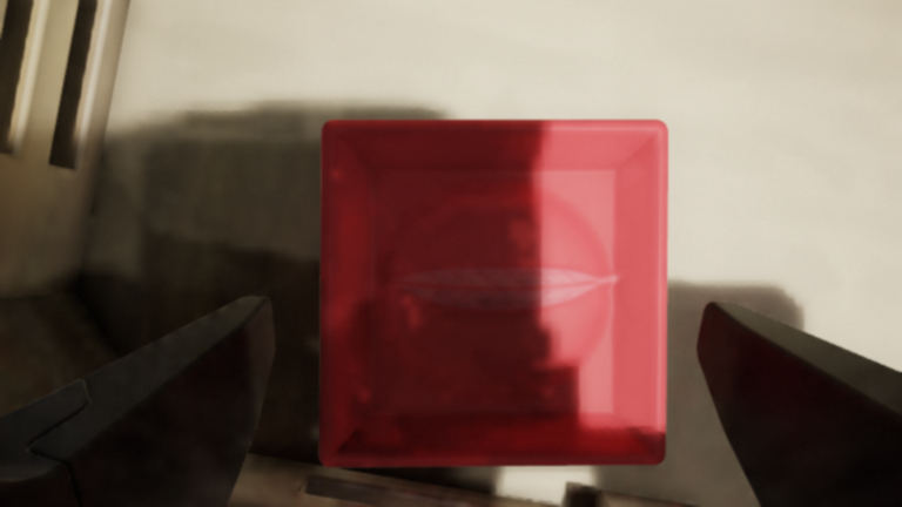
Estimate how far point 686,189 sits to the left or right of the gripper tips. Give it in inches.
2.0 inches to the right
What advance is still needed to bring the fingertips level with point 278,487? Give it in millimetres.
9 millimetres
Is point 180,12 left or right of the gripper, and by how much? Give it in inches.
2.7 inches to the left
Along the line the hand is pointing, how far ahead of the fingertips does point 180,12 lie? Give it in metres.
0.068 metres
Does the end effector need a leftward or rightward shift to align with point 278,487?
left
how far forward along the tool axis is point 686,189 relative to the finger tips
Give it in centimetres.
5.1 centimetres
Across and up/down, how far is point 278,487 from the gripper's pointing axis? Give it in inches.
1.6 inches to the left and 1.7 inches down
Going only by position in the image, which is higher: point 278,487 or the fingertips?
the fingertips
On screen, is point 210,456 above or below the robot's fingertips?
below
